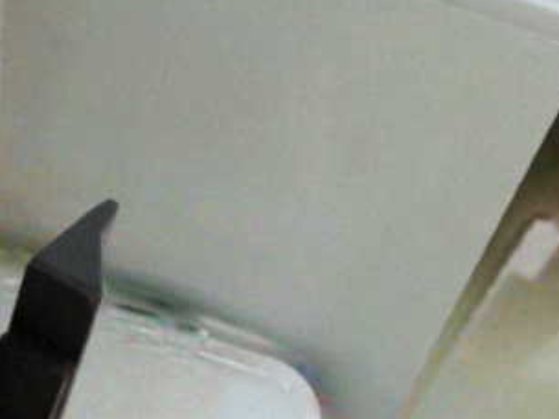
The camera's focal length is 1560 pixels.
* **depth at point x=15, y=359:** 39.1 cm
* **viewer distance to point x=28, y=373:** 39.2 cm
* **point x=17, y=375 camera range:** 39.3 cm
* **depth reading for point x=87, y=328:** 38.6 cm
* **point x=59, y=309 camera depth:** 38.6 cm
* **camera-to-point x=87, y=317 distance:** 38.4 cm
